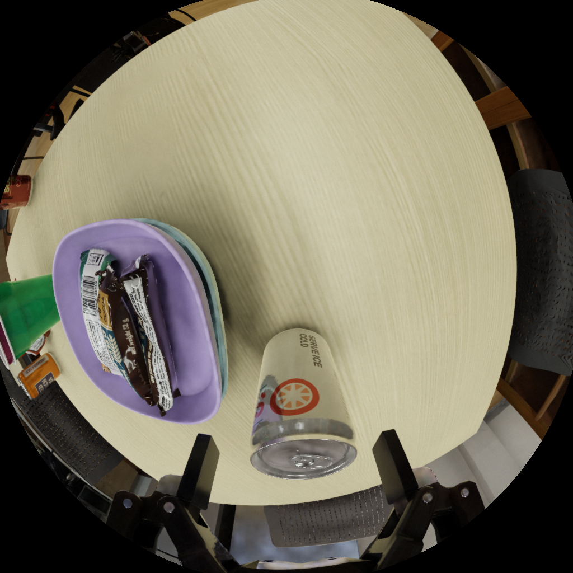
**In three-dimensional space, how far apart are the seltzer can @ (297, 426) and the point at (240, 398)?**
About 146 mm apart.

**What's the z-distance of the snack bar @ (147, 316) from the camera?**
Close to 111 mm.

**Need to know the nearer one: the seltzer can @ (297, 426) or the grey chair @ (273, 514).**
That's the seltzer can.

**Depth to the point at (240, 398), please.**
Roughly 195 mm from the viewpoint.

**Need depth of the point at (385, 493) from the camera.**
It's 54 mm away.

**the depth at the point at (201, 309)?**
110 mm or so.

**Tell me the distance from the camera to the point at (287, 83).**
It's 111 mm away.

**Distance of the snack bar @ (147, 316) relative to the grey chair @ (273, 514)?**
My estimate is 820 mm.

